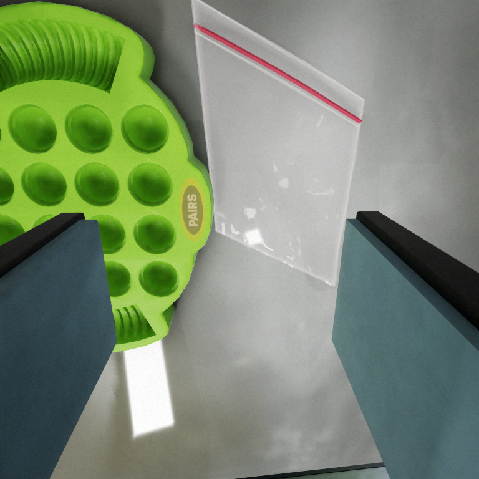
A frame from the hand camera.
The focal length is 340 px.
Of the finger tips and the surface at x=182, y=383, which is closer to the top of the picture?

The finger tips are nearer the top of the picture than the surface at x=182, y=383.

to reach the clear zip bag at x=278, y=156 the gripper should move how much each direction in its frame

2.1 centimetres to the right, 1.4 centimetres up and 8.4 centimetres forward in the gripper frame.

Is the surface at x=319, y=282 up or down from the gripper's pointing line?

For pointing at the surface at x=319, y=282, the required vertical shift in gripper coordinates is down.

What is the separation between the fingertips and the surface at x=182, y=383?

15.1 centimetres away.

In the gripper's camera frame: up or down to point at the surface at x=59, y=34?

Up.

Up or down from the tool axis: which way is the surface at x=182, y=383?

In the tool frame, the vertical direction toward the surface at x=182, y=383 is down.

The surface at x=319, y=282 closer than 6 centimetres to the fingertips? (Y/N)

N.

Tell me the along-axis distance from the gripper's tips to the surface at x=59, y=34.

About 8.5 centimetres.

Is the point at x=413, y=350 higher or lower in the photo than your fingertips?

The point at x=413, y=350 is lower in the photo.

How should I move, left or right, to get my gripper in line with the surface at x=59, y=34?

Easy: left.

